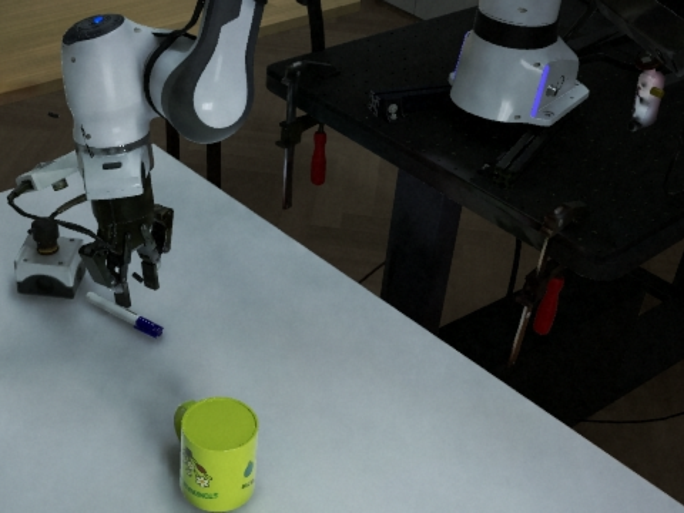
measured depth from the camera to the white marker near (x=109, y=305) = 1.33 metres
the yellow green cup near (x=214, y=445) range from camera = 1.02 metres
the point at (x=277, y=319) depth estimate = 1.36 metres
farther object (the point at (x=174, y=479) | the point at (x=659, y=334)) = the point at (x=659, y=334)
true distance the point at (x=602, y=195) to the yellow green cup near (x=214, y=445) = 0.64 metres
